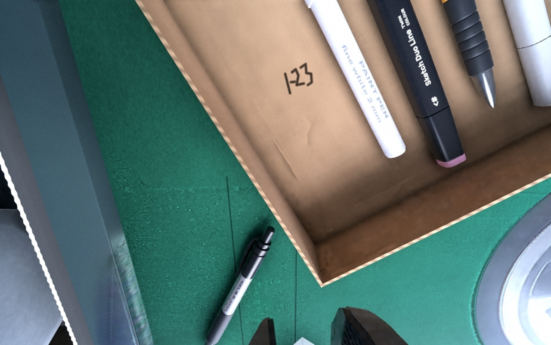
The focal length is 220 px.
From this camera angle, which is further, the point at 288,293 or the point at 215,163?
the point at 288,293

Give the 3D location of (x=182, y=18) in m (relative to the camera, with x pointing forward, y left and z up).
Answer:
(0.131, 0.054, 0.089)

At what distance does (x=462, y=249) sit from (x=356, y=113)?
0.453 feet

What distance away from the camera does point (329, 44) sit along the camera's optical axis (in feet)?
0.413

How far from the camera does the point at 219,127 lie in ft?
0.360

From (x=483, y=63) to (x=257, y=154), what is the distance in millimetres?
137

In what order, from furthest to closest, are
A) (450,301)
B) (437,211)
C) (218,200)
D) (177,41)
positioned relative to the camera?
(450,301)
(218,200)
(437,211)
(177,41)

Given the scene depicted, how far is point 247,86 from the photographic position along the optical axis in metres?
0.141

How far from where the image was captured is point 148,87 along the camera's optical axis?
14.6 cm

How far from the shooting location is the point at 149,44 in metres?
0.138

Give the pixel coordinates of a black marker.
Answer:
(434,125)

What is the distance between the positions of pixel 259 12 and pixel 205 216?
140 mm

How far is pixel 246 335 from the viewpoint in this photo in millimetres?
209

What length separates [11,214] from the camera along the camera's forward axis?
0.197 metres

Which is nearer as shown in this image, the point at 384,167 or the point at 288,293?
the point at 384,167

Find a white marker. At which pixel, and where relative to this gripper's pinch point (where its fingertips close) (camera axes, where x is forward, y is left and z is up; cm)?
(368, 89), offset (2.6, -4.1, 11.3)

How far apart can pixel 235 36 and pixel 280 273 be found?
0.175 meters

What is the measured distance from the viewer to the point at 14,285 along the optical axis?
181 millimetres

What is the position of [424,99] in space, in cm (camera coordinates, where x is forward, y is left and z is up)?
(12.6, -8.4, 4.1)
